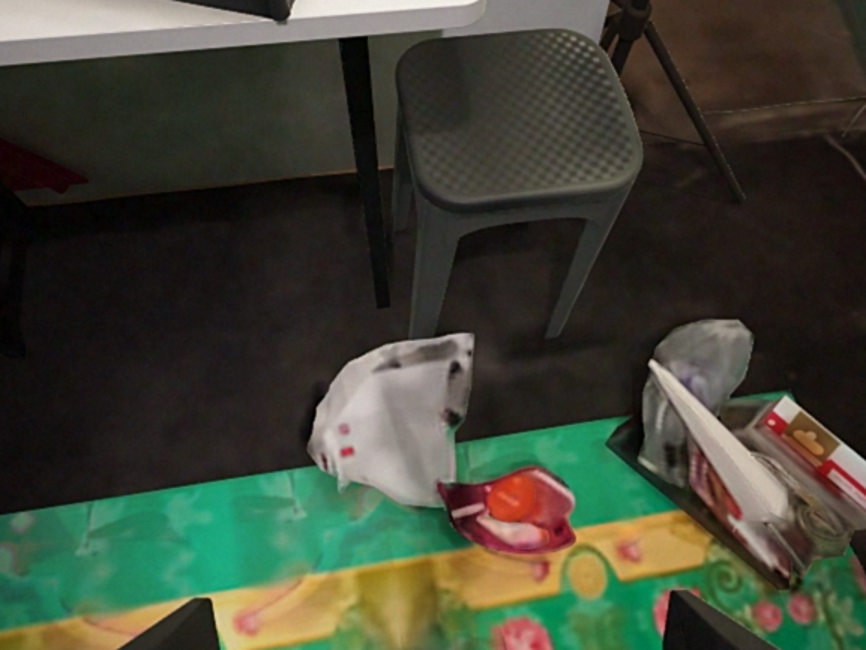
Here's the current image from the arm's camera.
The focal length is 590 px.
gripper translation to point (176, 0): left by 165mm, up by 162mm, forward by 343mm
